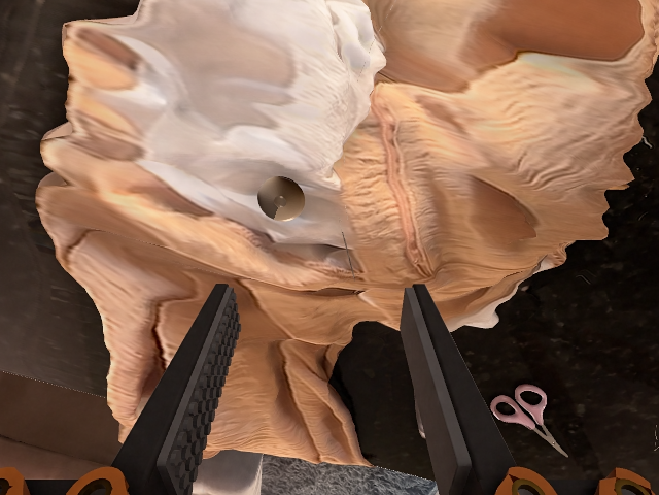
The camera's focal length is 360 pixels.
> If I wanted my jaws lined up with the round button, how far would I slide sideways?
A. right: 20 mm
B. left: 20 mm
B
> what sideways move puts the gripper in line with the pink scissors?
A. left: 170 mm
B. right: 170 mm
B
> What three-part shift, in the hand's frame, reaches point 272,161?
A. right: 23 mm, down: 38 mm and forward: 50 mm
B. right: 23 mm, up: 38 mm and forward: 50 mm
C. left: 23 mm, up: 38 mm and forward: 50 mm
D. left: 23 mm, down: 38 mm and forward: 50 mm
C
